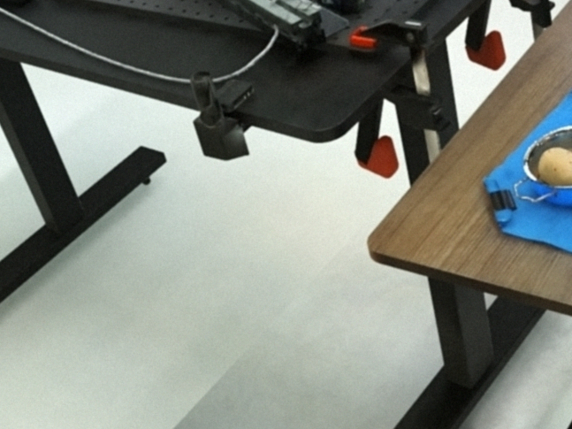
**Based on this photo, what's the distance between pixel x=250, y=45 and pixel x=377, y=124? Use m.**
0.18

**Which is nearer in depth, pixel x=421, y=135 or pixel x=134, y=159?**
pixel x=421, y=135

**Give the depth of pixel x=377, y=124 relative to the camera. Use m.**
1.33

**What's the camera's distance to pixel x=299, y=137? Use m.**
1.18

